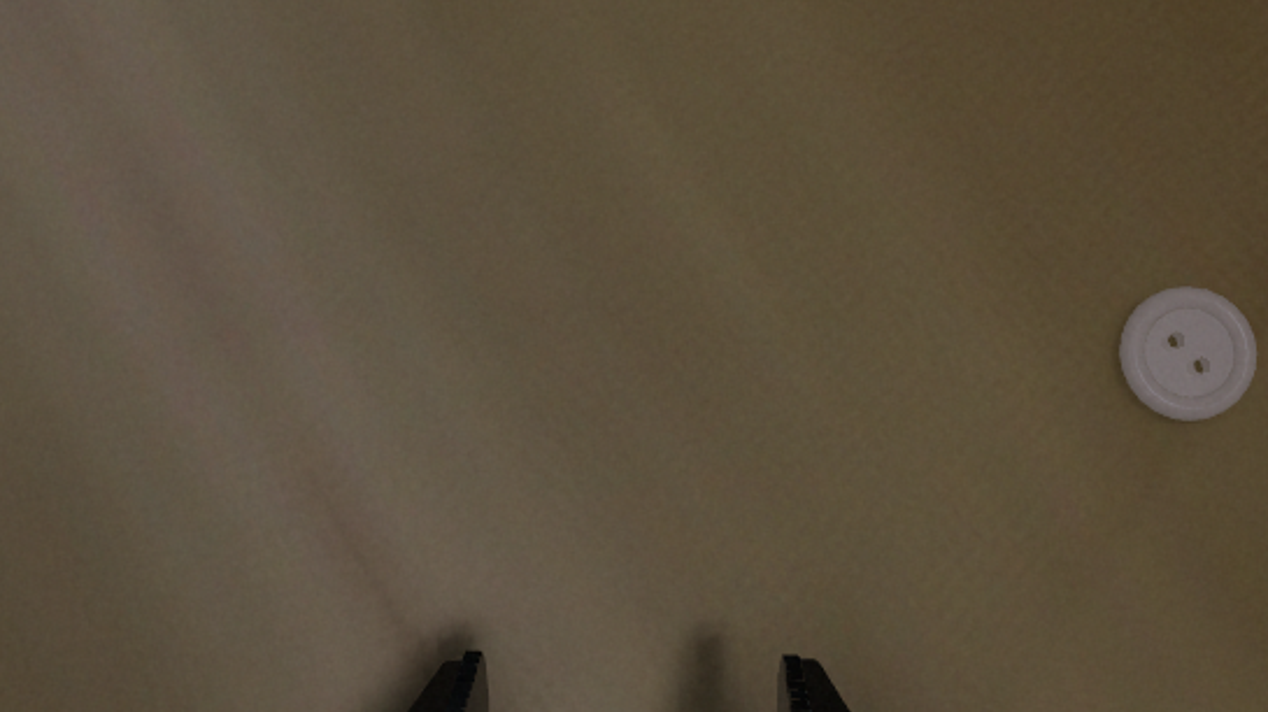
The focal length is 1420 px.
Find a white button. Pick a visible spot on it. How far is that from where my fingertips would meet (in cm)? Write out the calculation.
Where the fingertips would meet: at (633, 673), depth ~ 9.2 cm
White button: at (1227, 357), depth ~ 12.1 cm
Ahead = object depth - fingertip depth = 12.1 - 9.2 = 2.9 cm
Right of the fingertips ~ 5.0 cm
Down from the fingertips ~ -2.1 cm
Distance = sqrt(ahead**2 + right**2 + down**2) = sqrt(2.9**2 + 5.0**2 + (-2.1)**2) = 6.1 cm
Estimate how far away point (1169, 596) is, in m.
0.121
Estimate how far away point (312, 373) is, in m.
0.122
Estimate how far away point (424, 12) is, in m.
0.126
